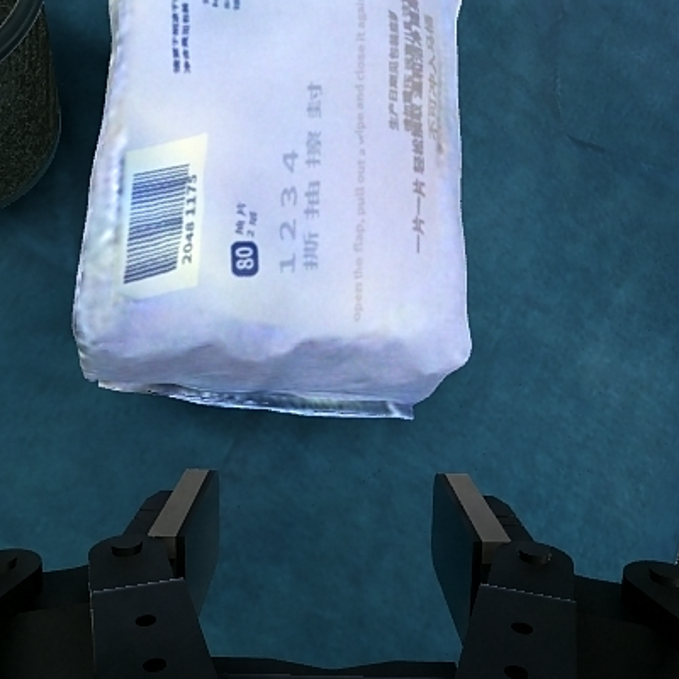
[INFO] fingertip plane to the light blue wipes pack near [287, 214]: 4.1 cm
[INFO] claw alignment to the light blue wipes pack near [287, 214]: left by 1.0 cm, up by 6.7 cm
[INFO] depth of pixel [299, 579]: 26.7 cm
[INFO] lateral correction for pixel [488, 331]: right
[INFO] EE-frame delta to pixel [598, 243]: right by 13.2 cm, up by 5.6 cm, forward by 19.4 cm
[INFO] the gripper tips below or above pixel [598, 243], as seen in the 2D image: below
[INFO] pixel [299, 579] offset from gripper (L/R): left by 0.9 cm
